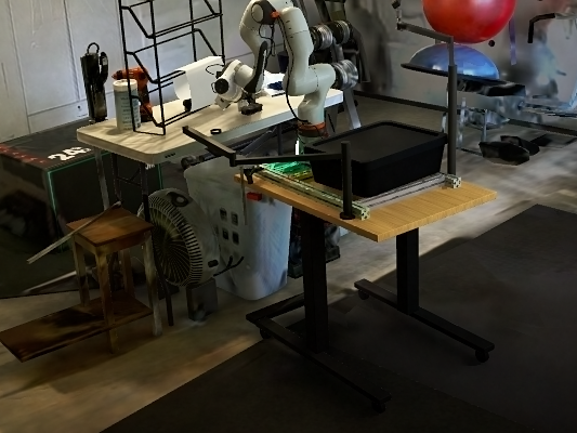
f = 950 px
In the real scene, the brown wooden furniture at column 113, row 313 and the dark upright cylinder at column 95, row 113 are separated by 100 cm, point to point.
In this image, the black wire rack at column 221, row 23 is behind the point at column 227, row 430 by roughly 90 cm.
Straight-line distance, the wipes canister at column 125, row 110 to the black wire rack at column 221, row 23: 63 cm.
